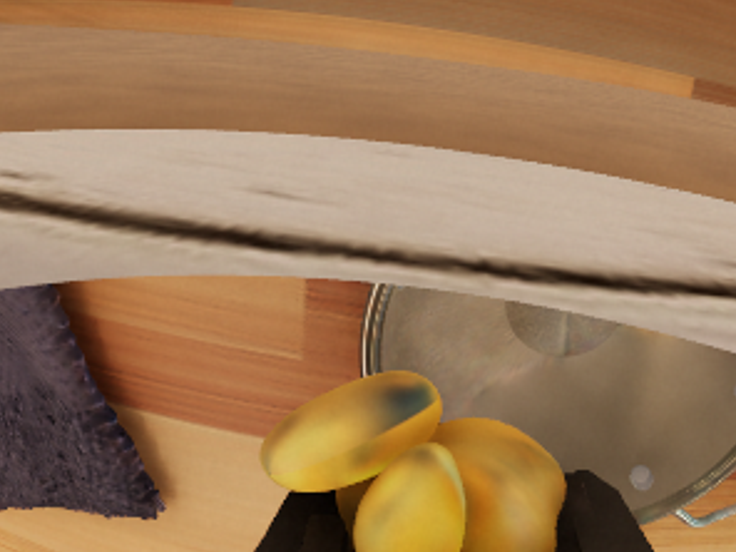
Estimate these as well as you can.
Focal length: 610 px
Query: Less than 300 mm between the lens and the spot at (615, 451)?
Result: Yes
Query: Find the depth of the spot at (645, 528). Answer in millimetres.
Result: 173
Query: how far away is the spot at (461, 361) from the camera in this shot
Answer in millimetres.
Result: 149
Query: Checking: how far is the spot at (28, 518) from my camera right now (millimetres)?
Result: 213
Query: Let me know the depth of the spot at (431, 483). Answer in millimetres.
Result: 74
